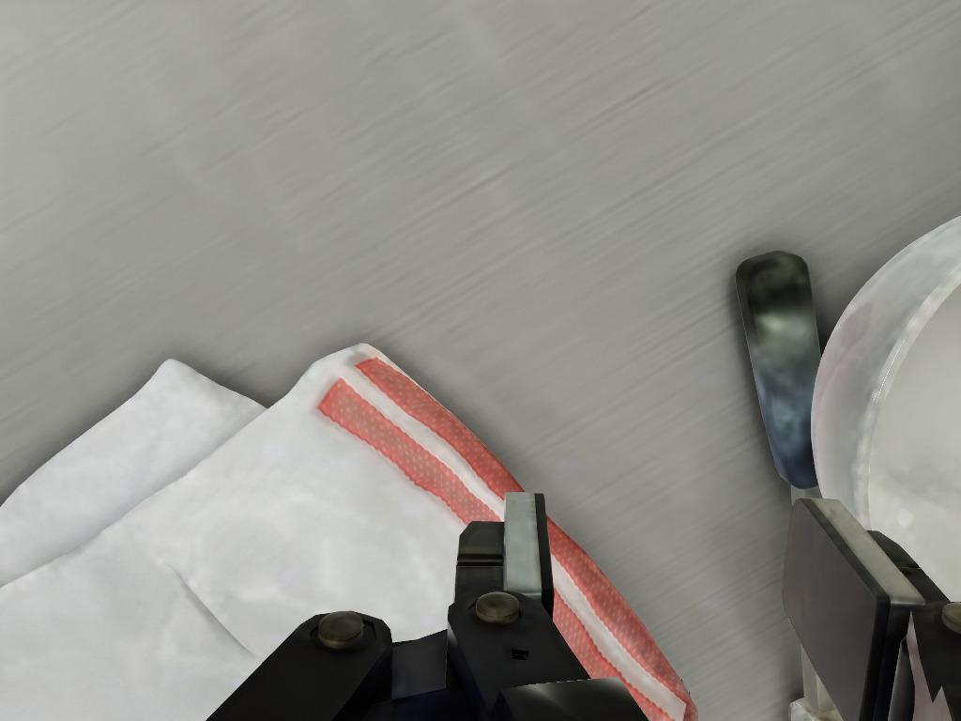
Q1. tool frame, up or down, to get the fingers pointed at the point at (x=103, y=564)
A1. down

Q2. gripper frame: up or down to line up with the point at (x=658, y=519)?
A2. down

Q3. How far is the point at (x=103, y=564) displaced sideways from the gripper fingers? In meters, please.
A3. left: 0.131 m

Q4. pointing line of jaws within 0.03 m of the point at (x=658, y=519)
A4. nope

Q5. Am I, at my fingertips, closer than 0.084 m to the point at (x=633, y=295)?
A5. nope

